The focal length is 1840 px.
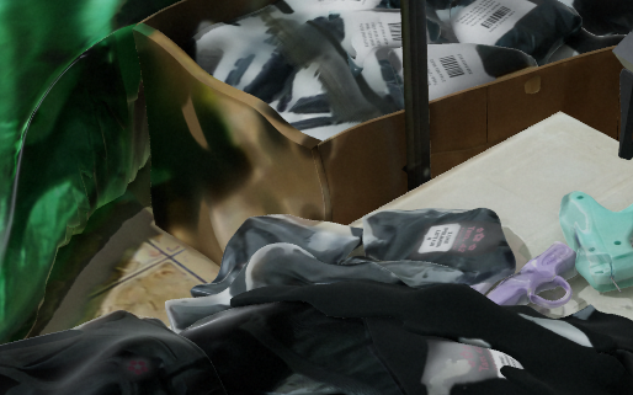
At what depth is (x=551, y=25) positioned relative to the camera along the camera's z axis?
9.176ft

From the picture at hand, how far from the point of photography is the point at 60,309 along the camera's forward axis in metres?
2.912

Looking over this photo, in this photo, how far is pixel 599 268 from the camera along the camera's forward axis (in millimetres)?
1601

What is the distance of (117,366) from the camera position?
1.338 meters

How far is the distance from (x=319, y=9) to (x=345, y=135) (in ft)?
1.439

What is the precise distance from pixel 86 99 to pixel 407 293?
1.647 meters

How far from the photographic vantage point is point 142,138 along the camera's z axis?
3.162 meters

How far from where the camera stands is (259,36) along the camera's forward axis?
116.35 inches

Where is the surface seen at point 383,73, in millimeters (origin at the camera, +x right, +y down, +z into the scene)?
(97, -181, 2710)

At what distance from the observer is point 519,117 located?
2.671 m

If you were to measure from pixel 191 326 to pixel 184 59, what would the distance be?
132.7cm

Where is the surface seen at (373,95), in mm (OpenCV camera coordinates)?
(82, -148, 2697)

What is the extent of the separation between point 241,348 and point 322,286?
85mm

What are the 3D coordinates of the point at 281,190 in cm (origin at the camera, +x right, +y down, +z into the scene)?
(-5.1, -1.1, 267.4)

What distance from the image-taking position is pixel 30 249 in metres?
2.873

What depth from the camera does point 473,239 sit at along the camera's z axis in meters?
1.638
